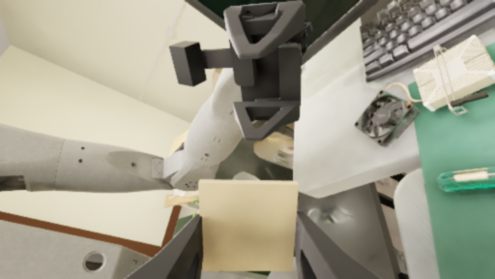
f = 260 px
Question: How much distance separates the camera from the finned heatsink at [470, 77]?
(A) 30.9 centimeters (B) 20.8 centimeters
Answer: A

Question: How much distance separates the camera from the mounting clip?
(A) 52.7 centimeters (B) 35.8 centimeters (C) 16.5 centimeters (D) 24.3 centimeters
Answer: B

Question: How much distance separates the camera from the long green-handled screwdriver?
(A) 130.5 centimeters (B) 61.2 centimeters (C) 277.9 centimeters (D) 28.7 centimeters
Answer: D

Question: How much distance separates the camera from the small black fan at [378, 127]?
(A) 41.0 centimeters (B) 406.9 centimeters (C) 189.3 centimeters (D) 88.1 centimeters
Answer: A

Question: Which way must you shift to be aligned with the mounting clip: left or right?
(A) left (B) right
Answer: B

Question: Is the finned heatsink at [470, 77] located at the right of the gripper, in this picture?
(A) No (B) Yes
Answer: B

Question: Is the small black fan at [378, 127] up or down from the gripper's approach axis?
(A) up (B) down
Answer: B

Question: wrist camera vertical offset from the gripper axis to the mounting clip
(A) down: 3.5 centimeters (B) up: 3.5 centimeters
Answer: B

